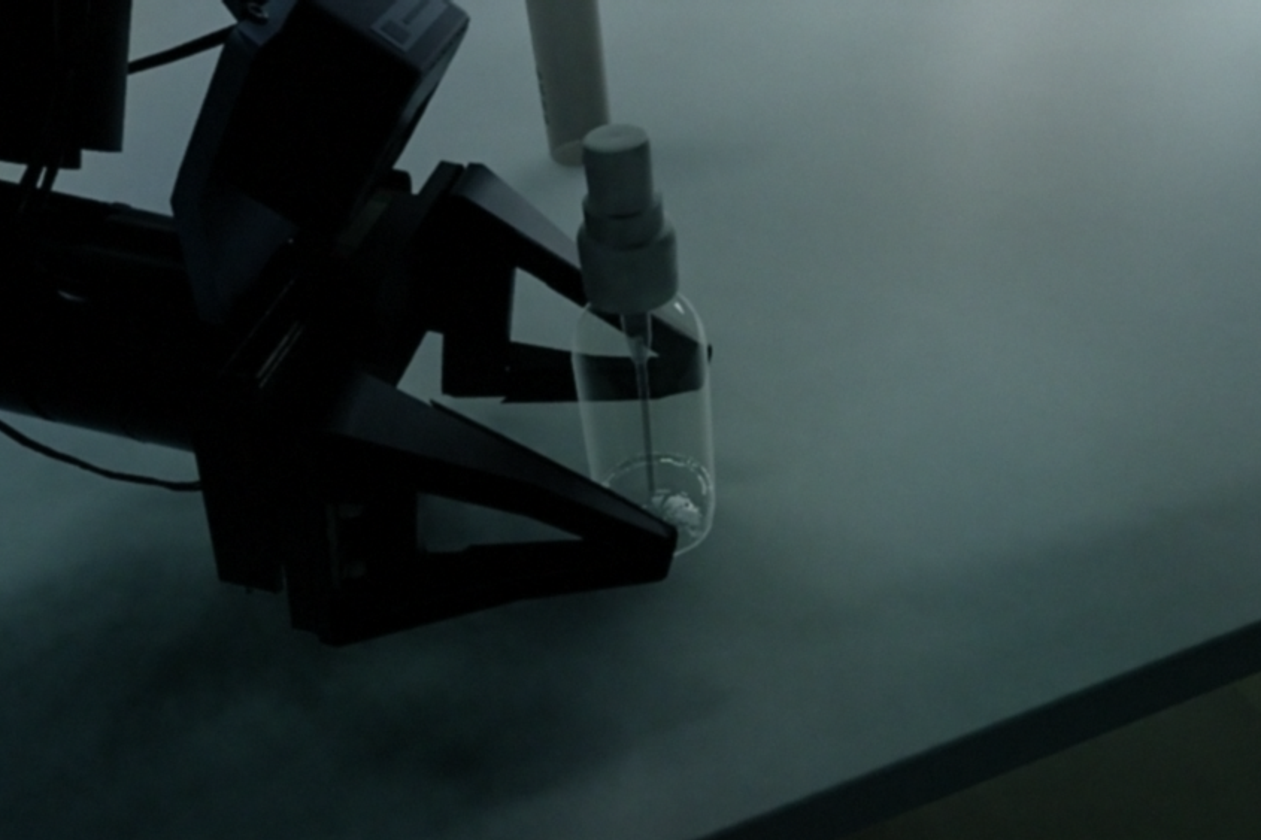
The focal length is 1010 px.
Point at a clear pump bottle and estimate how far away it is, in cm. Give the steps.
Location: (612, 357)
Opposite edges: (571, 343), (705, 336)
Size in pixels = √((705 − 571)² + (343 − 336)²) = 134 px
Real size ≈ 3.1 cm
Depth = focal length × real size ÷ size in pixels = 1010 × 3.1 ÷ 134 = 23.4 cm
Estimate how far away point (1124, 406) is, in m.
0.296
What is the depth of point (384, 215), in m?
0.246
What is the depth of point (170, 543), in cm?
29.6
